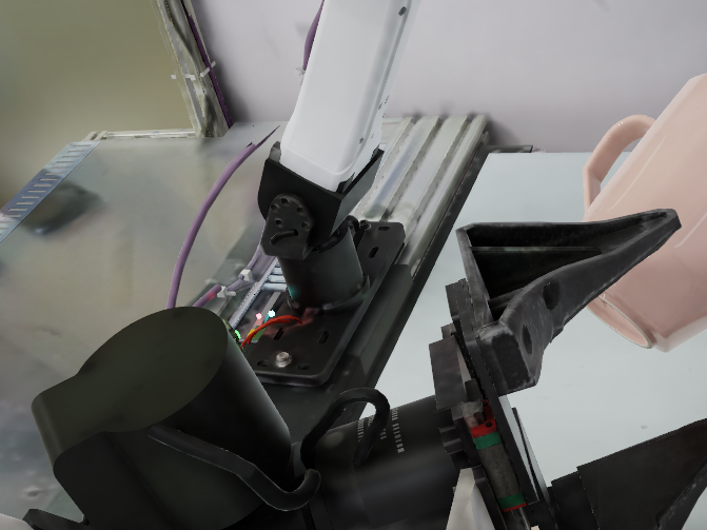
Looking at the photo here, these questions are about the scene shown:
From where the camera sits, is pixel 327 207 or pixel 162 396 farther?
pixel 327 207

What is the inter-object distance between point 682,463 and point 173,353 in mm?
203

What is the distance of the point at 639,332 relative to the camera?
509mm

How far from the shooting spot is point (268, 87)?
3.851 ft

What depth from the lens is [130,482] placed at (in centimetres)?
34.3

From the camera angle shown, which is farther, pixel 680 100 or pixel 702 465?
pixel 680 100

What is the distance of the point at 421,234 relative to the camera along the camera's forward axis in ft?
3.110

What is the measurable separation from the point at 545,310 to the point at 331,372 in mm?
476

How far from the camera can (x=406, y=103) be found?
3.680 feet

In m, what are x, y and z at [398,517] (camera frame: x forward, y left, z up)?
(0.367, -0.015, -0.085)

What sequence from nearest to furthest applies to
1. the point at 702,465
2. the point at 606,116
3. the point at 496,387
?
the point at 496,387 → the point at 702,465 → the point at 606,116

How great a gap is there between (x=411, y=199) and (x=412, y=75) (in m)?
0.165

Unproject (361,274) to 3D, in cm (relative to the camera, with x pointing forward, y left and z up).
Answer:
(87.0, -0.7, -0.8)

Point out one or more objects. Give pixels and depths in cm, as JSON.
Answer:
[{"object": "purple cable", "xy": [195, 33], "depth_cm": 114.6}]

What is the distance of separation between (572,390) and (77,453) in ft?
1.589

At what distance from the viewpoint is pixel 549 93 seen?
1054mm

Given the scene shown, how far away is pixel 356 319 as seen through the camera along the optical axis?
85.2cm

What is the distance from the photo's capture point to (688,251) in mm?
469
